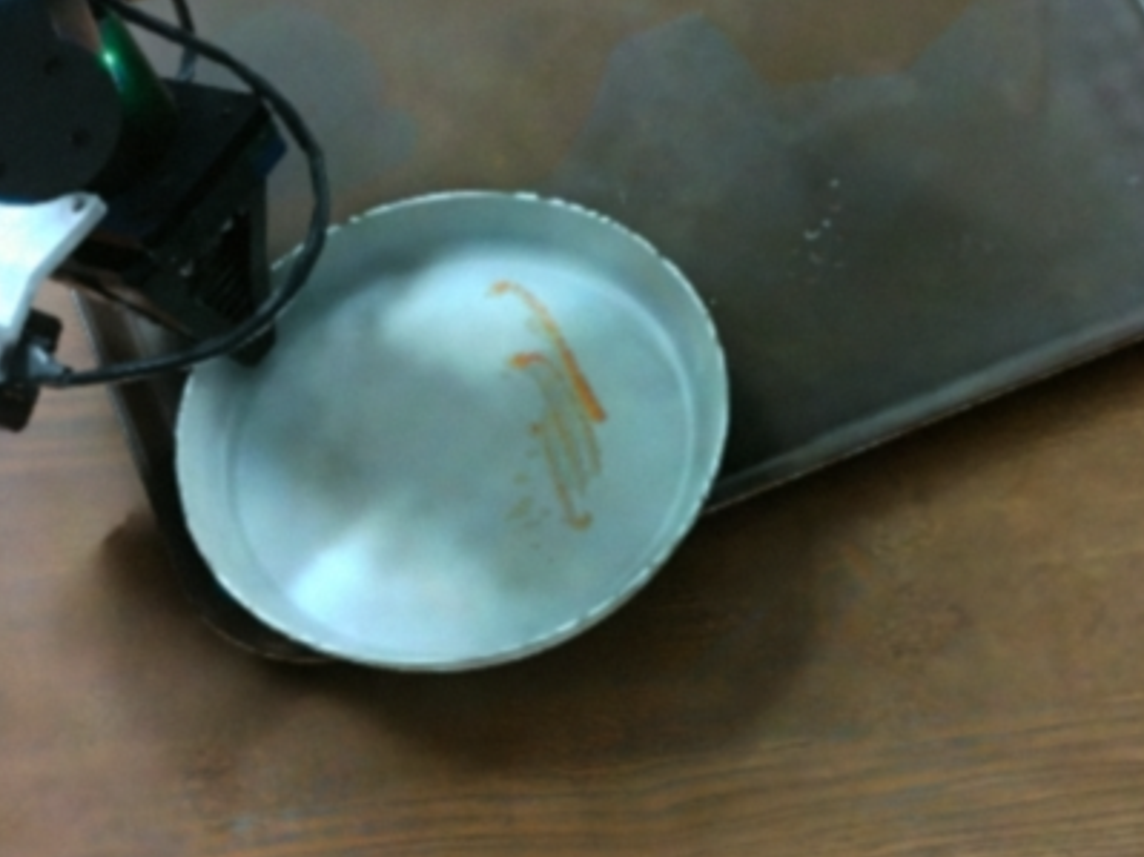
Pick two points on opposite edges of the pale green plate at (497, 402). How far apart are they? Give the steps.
Actual size ≈ 18.3 cm
Edge pixels: (270, 627), (646, 243)
Size in the image = √((646 - 270)² + (627 - 243)²) = 537 px
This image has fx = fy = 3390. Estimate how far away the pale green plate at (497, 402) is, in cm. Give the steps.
Distance = focal length × actual size / size in the image = 3390 × 18.3 / 537 = 115.5 cm
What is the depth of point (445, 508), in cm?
112.2
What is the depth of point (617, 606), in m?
1.087
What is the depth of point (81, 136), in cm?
97.9
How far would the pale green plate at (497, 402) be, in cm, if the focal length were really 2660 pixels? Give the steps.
Distance = focal length × actual size / size in the image = 2660 × 18.3 / 537 = 90.6 cm
